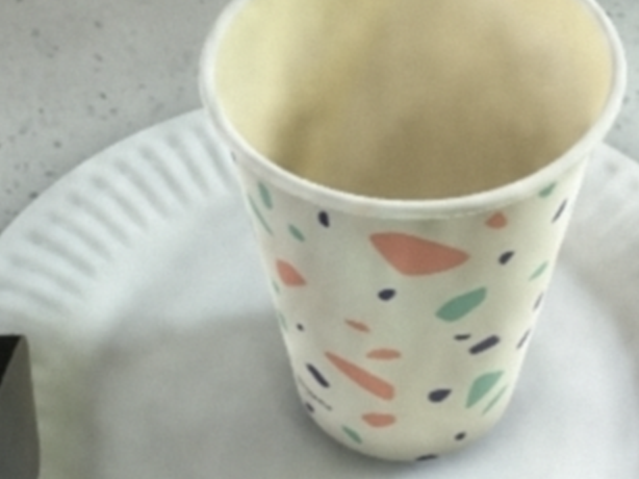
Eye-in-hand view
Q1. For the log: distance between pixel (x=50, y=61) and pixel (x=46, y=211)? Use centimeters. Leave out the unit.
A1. 9.1

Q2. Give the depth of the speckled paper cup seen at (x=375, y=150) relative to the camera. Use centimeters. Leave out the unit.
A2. 33.4

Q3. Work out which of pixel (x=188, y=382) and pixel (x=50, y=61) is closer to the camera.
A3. pixel (x=188, y=382)

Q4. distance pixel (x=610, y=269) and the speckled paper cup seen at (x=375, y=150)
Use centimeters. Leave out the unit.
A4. 8.2

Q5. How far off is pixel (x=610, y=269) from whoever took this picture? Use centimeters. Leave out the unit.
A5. 36.5

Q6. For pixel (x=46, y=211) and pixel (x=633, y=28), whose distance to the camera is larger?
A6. pixel (x=633, y=28)

